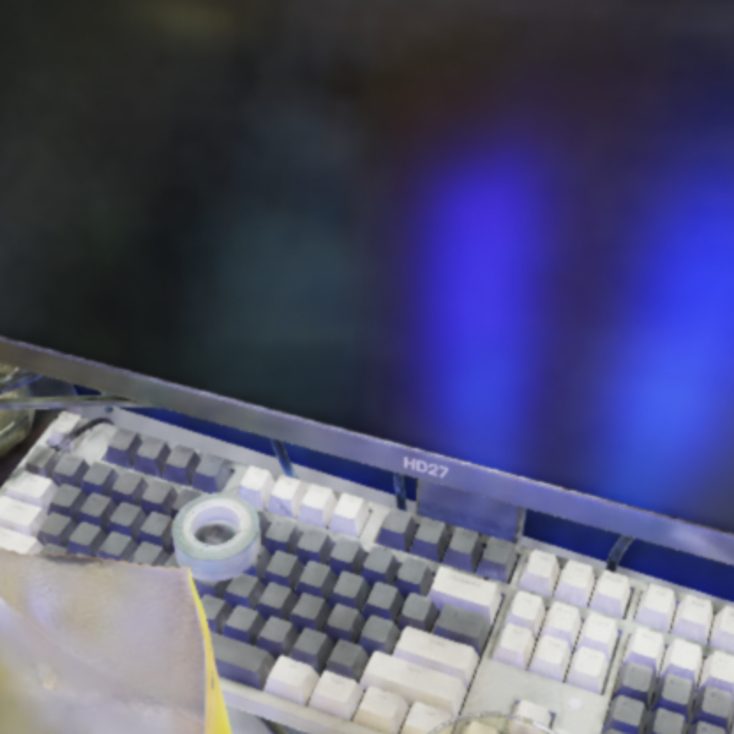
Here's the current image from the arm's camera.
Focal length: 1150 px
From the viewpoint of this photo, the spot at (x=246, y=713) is 58.2 cm away.
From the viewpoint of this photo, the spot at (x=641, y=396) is 42.2 cm away.
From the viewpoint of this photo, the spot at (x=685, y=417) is 42.0 cm away.
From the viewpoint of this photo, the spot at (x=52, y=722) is 35.4 cm away.
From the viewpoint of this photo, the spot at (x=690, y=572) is 65.2 cm away.
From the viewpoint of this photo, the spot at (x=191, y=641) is 31.3 cm away.
